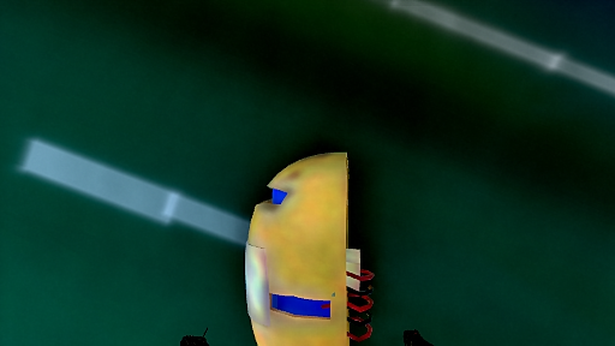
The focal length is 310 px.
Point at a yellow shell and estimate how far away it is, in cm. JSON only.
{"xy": [308, 218], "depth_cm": 9.4}
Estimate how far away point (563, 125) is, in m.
0.121
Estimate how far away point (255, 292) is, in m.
0.104
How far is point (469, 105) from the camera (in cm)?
12.0
